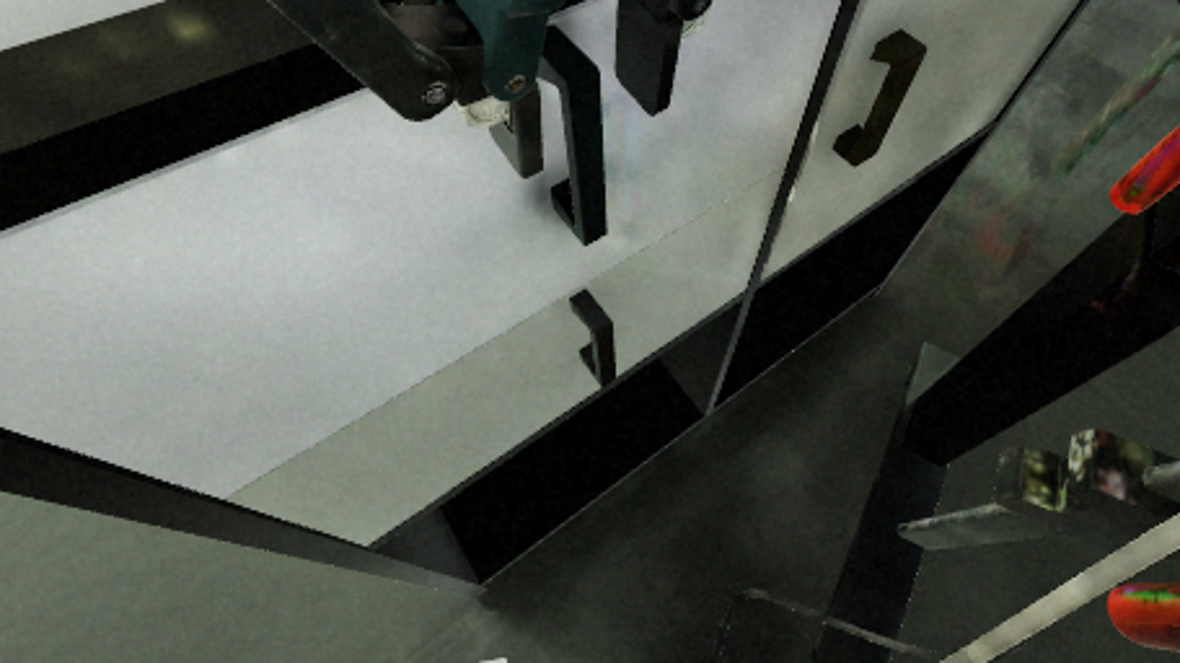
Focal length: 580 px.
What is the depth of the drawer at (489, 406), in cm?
36.4
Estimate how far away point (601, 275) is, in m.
0.32
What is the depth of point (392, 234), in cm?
20.4
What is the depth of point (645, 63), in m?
0.17
